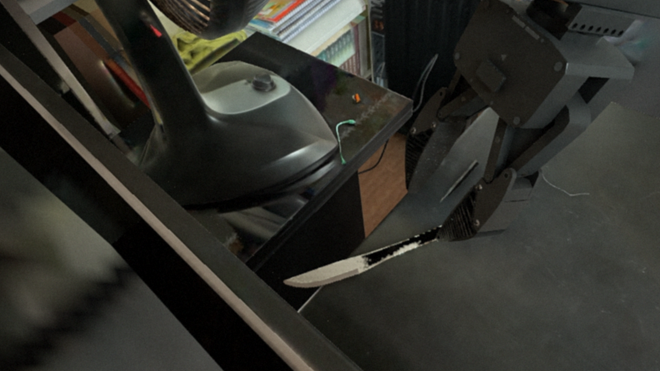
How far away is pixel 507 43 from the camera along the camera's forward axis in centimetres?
25.0

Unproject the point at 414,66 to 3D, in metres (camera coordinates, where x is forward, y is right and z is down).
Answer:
(1.191, 0.232, -0.329)

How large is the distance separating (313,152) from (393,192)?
76.4 cm

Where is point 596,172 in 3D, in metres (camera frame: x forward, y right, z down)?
(0.413, 0.251, -0.012)

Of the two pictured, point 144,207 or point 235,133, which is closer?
point 144,207

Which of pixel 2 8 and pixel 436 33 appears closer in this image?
pixel 2 8

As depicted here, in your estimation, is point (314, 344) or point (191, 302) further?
point (191, 302)

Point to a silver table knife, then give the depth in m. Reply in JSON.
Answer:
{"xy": [307, 278], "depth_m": 0.379}

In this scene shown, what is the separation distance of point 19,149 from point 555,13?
1178mm

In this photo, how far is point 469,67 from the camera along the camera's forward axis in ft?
0.908

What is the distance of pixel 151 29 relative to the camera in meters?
0.485

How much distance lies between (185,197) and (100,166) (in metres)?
0.232

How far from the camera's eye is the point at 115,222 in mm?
1327

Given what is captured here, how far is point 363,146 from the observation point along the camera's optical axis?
0.641 metres

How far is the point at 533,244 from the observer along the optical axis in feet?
1.233

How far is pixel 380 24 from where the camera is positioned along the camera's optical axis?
114.7cm

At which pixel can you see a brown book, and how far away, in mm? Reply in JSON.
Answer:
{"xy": [107, 34], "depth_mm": 832}

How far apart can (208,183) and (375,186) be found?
83.5 cm

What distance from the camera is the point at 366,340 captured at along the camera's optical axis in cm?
34.2
